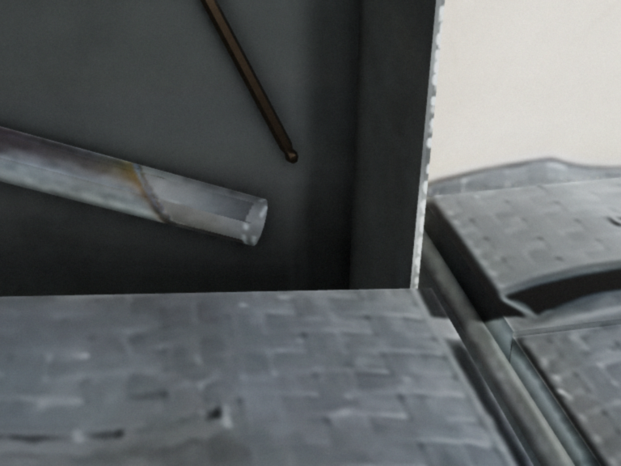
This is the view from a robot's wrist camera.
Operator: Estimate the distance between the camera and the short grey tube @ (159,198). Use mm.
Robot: 570
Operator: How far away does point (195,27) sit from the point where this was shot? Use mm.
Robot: 564
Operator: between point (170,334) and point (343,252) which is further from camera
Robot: point (343,252)
